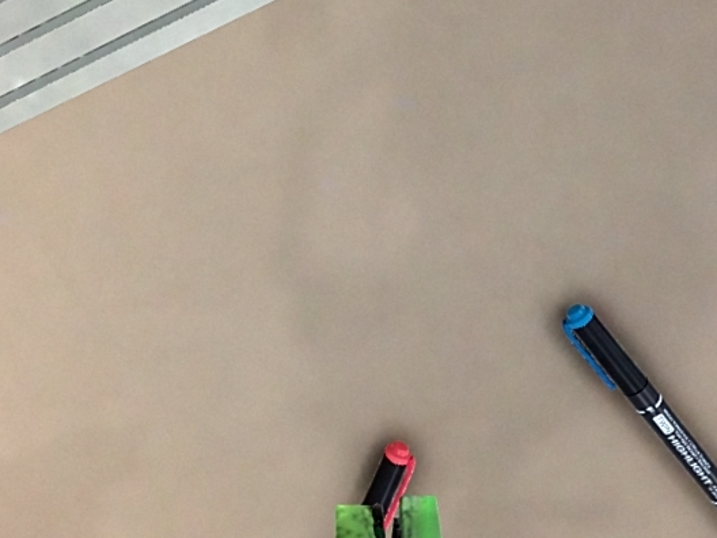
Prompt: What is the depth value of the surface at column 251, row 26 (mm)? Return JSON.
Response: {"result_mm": 207}

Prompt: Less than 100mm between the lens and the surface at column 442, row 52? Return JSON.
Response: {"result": false}

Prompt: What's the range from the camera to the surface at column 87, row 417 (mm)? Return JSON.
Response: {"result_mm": 249}

